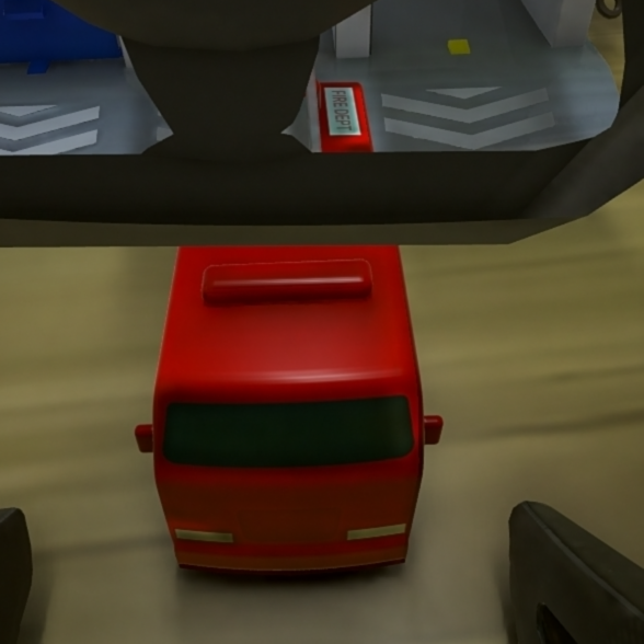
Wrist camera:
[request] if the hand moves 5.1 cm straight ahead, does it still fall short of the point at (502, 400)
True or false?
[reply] False
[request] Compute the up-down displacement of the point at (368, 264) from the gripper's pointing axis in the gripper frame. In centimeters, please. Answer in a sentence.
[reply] Viewed through the wrist-mounted camera, the point at (368, 264) is displaced vertically from the gripper's boresight by 4 cm up.
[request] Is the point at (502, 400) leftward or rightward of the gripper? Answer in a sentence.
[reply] The side of the gripper that the point at (502, 400) is on is the right.
